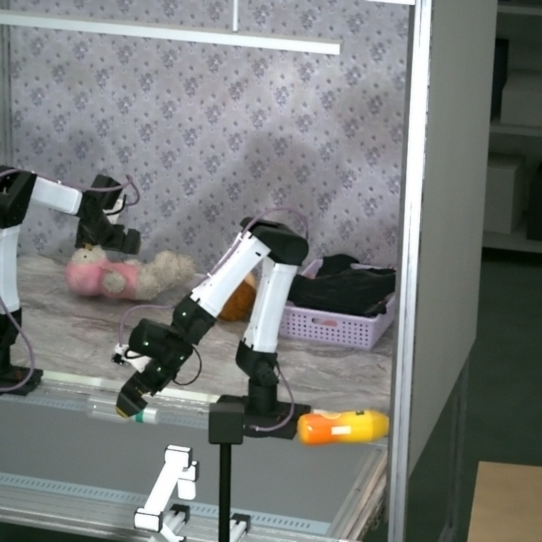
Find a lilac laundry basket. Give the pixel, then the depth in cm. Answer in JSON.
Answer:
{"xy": [348, 340], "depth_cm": 448.8}

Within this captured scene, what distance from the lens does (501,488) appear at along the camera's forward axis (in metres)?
3.861

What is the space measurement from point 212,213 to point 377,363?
697 millimetres

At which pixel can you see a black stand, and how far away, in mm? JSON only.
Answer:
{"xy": [224, 420], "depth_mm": 2854}

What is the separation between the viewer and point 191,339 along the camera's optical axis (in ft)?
12.938

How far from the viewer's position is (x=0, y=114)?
4880mm

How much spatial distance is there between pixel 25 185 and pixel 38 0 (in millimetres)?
830

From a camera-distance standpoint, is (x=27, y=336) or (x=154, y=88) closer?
(x=27, y=336)

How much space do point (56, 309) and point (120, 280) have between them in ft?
0.579

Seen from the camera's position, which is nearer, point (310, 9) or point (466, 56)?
point (466, 56)

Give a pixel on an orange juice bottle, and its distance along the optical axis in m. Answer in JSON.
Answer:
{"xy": [370, 421], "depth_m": 3.987}

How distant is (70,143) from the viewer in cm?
491.2

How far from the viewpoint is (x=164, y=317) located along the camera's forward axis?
464.2cm

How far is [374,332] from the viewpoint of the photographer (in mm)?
4471

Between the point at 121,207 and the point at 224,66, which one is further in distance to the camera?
the point at 224,66

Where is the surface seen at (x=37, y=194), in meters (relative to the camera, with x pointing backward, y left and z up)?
(-4.200, 0.506, 0.166)

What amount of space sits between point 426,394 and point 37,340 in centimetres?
94.4

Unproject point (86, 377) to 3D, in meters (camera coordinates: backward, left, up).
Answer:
(-4.309, 0.410, -0.237)

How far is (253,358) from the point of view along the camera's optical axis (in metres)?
4.029

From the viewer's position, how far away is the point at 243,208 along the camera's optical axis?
484.2 cm
